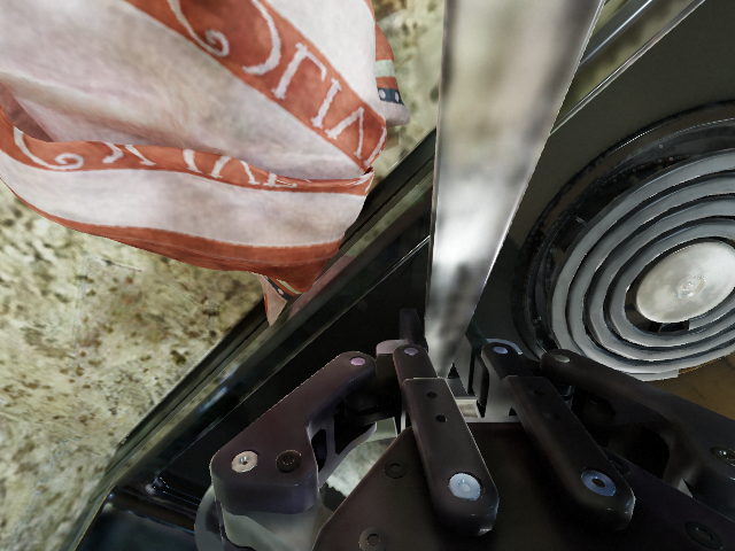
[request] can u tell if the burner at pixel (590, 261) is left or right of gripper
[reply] Right.
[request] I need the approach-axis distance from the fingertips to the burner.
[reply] Around 3.1 cm.
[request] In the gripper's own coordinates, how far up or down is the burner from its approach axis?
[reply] Up: 2.3 cm.
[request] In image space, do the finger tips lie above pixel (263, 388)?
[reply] Yes.
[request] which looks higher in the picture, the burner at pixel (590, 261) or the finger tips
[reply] The burner at pixel (590, 261).
